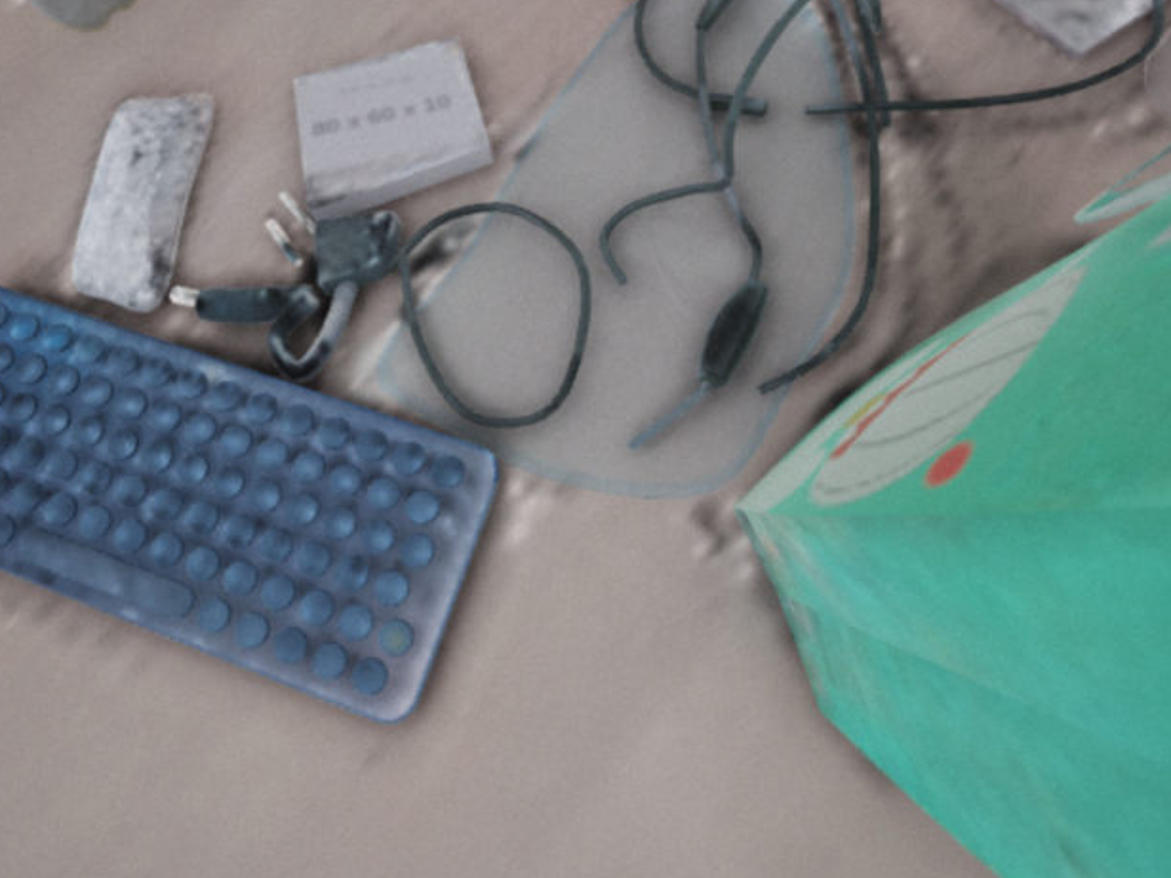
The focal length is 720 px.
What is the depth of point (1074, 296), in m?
0.172
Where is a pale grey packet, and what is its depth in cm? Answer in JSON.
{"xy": [134, 212], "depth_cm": 35.3}
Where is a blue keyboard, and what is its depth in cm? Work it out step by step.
Pixel: (370, 560)
Edges: (129, 620), (224, 361)
Size in the image = sqrt((224 - 129)**2 + (620 - 361)**2) = 276 px
Physical size ~ 11.6 cm
Depth = focal length * physical size / size in the image = 720 * 11.6 / 276 = 30.3 cm
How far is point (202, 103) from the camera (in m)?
0.372
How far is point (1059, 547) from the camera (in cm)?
12.4
